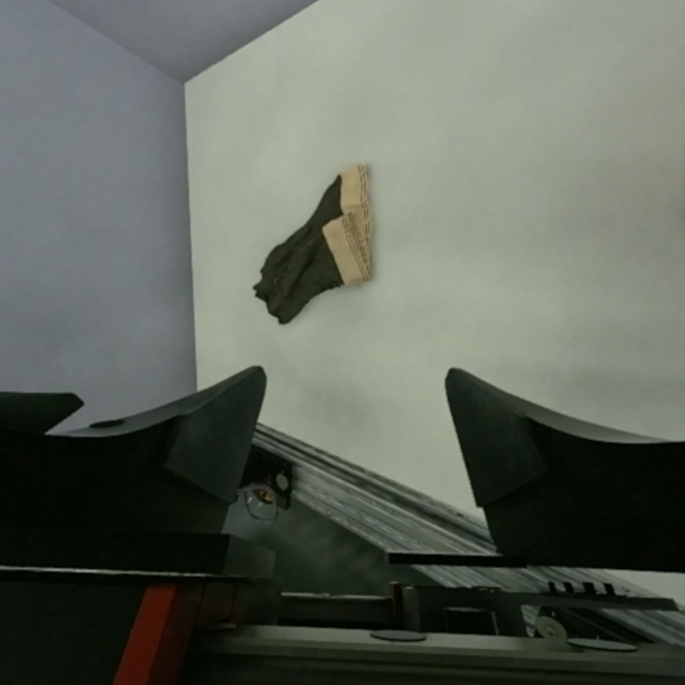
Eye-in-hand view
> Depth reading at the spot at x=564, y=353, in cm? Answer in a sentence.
In camera coordinates, the spot at x=564, y=353 has a depth of 31.0 cm.
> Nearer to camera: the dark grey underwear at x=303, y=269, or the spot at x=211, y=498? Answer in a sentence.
Comparing the dark grey underwear at x=303, y=269 with the spot at x=211, y=498, the nearer to the camera is the spot at x=211, y=498.
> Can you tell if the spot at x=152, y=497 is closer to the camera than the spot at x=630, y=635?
Yes.
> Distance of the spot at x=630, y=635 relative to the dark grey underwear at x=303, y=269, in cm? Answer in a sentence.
A straight line from the dark grey underwear at x=303, y=269 to the spot at x=630, y=635 would be 59.1 cm long.
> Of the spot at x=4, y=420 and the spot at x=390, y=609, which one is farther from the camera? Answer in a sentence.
Of the spot at x=390, y=609 and the spot at x=4, y=420, the more distant from the viewpoint is the spot at x=4, y=420.
